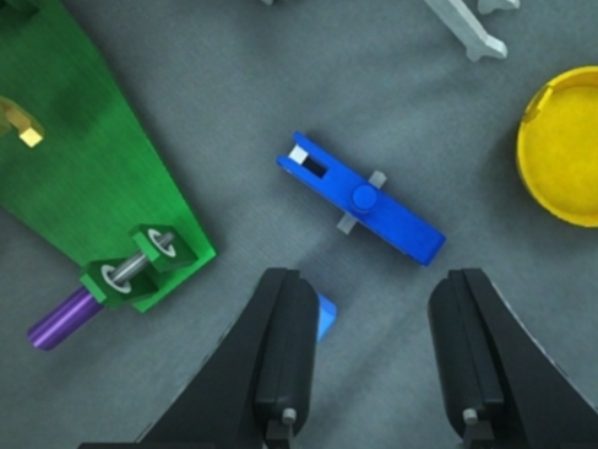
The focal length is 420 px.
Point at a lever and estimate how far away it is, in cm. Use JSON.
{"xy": [341, 193], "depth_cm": 23.2}
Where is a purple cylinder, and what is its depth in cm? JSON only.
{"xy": [48, 333], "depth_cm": 19.6}
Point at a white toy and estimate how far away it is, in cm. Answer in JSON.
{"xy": [465, 32], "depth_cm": 22.1}
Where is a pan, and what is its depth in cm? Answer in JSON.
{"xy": [593, 144], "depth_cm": 24.5}
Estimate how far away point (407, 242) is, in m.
0.234
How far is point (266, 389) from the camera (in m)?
0.097
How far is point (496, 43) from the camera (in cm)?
23.0
